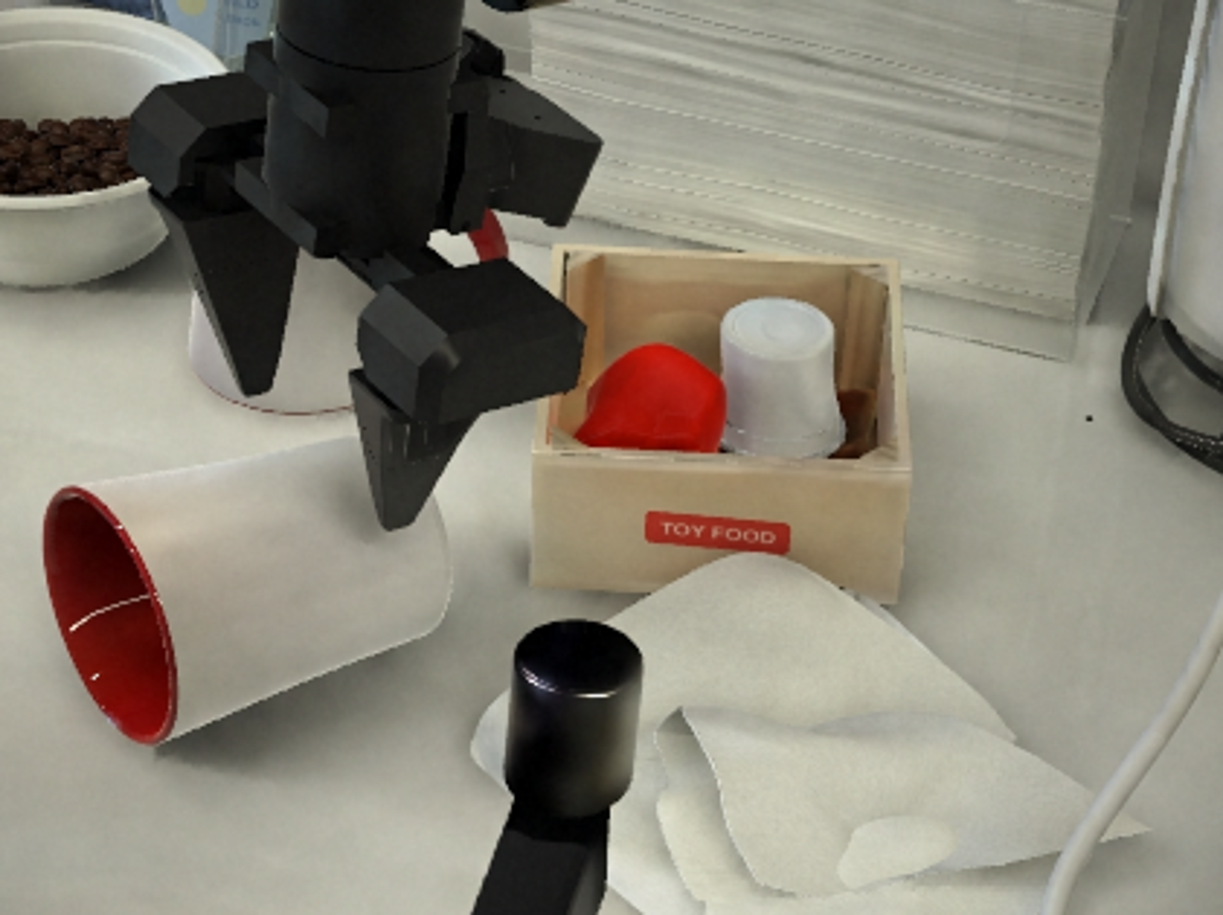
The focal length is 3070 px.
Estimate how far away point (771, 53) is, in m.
1.212
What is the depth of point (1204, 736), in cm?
104.6
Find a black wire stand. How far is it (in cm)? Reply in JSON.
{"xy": [1137, 393], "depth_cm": 118.4}
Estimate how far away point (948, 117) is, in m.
1.200
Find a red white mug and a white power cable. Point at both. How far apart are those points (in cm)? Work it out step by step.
Red white mug: at (155, 588), depth ≈ 97.4 cm
White power cable: at (1079, 843), depth ≈ 91.5 cm
Gap in the image plane ≈ 29.3 cm
Depth gap = 97.4 − 91.5 = 5.9 cm
Straight-line distance = √(gap in the image plane² + depth gap²) = √(29.3² + 5.9²) = 29.9 cm
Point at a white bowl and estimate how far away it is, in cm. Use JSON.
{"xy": [56, 245], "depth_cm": 121.6}
